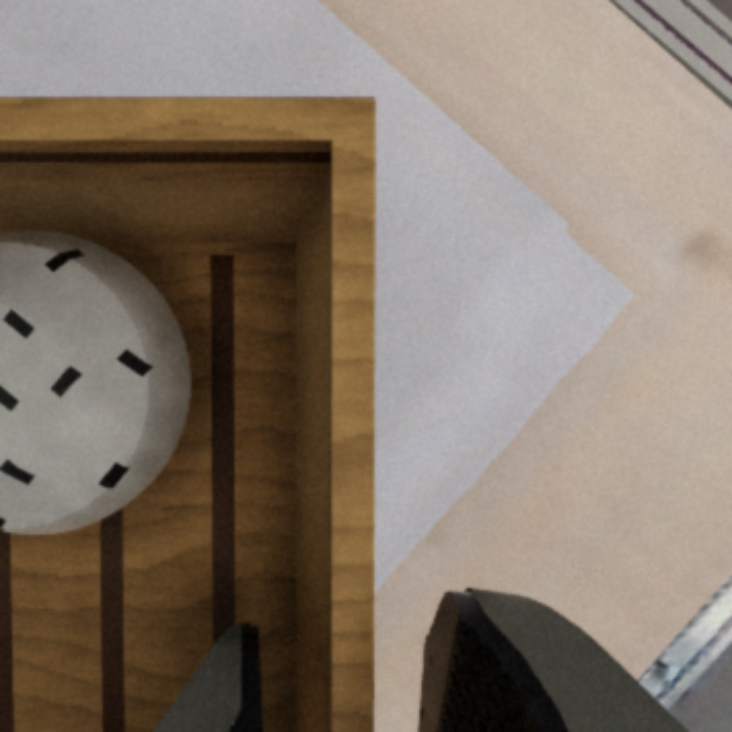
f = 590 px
finger-to-point at (383, 572) gap (inches): 4.5
